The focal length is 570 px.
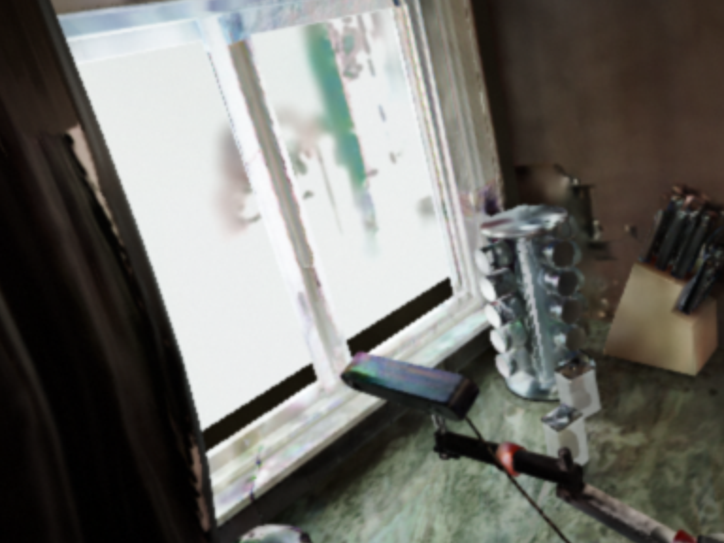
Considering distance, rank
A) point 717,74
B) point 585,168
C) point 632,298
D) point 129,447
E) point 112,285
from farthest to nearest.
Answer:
point 585,168, point 632,298, point 717,74, point 129,447, point 112,285

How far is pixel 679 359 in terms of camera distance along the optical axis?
3.280 feet

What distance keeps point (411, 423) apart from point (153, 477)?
512 millimetres

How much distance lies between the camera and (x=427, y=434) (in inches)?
41.84

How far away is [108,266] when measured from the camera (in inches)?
27.41

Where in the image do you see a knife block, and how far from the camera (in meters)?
(653, 338), 1.024 meters

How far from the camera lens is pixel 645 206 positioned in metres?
1.066

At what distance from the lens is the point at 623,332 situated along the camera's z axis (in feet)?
3.512

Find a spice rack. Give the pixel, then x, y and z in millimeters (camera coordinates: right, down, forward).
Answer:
(519, 315), at (297, 83, 1034)

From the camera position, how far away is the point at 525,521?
32.14 inches

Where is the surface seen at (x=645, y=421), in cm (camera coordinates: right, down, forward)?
(48.6, 25.6, 92.8)

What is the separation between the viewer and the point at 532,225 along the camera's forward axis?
0.968m

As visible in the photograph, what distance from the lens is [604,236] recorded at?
1165 millimetres

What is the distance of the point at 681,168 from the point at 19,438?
108.9 centimetres

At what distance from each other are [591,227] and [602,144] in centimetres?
18.6

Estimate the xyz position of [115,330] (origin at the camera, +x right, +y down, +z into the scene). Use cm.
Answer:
(-29.7, 7.2, 72.1)

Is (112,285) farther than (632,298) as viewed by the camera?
No

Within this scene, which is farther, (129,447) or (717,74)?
(717,74)

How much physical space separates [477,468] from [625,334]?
0.402m

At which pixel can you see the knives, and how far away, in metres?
[689,238], 0.913 metres
